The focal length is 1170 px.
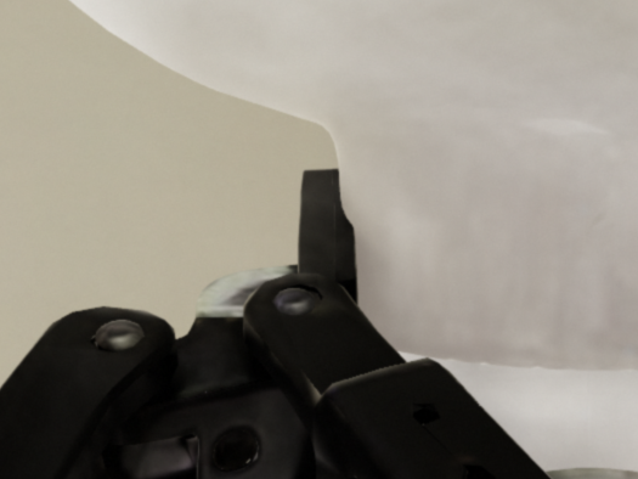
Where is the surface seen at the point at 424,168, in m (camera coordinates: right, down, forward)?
(0.012, -0.008, 0.134)

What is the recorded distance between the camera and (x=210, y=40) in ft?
0.439

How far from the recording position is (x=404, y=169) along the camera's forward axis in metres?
0.137

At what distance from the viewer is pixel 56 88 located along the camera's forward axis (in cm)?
81.2

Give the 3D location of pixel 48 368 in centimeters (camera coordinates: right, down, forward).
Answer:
(-2.6, 1.2, 11.5)

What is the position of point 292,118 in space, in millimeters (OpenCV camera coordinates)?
(-21, -96, 918)

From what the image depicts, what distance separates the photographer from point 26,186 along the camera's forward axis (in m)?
0.803

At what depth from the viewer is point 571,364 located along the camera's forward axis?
0.128m

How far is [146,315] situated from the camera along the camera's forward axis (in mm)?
124

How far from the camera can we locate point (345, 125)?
0.146 m

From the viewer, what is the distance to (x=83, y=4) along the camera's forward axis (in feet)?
0.447

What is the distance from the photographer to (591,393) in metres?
0.135
